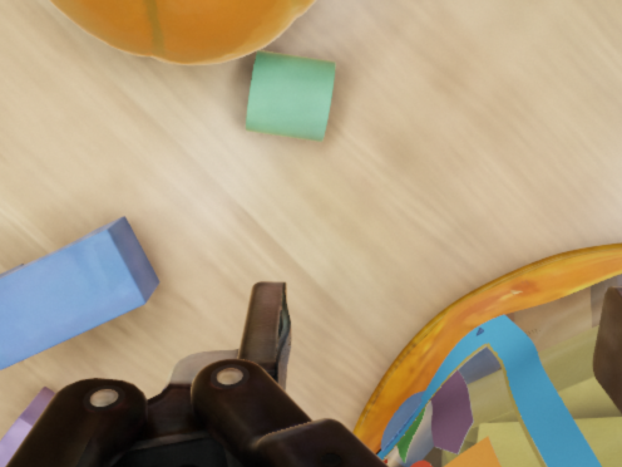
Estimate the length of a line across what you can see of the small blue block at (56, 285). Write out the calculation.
Actual size ~ 3.8 cm
Edges: (42, 256), (79, 333)
Apparent size = sqrt((79 - 42)**2 + (333 - 256)**2) = 85 px
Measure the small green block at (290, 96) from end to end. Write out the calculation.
Actual size ~ 3.6 cm
Edges: (249, 90), (331, 102)
Apparent size = sqrt((331 - 249)**2 + (102 - 90)**2) = 83 px
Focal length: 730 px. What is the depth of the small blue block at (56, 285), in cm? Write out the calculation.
Depth = focal length * actual size / apparent size = 730 * 3.8 / 85 = 32.6 cm
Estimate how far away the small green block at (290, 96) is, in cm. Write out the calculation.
Depth = focal length * actual size / apparent size = 730 * 3.6 / 83 = 31.7 cm
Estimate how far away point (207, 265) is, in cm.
36.1
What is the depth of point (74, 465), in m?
0.09
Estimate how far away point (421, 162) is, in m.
0.35
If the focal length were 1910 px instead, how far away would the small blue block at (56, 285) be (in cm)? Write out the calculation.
Depth = focal length * actual size / apparent size = 1910 * 3.8 / 85 = 85.4 cm
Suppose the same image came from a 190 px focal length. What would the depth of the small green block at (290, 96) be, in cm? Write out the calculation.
Depth = focal length * actual size / apparent size = 190 * 3.6 / 83 = 8.2 cm
